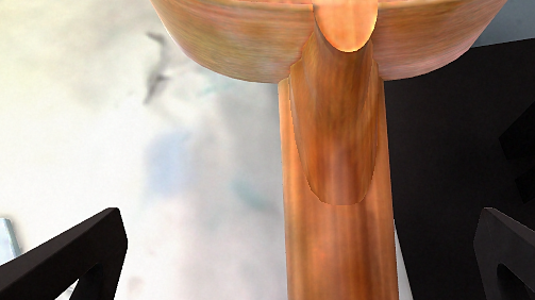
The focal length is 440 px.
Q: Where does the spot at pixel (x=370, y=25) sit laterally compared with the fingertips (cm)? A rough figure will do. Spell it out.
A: Two centimetres to the right.
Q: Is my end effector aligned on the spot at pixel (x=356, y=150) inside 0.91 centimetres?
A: No.
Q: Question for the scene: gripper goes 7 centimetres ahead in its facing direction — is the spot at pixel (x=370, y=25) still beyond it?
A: No.
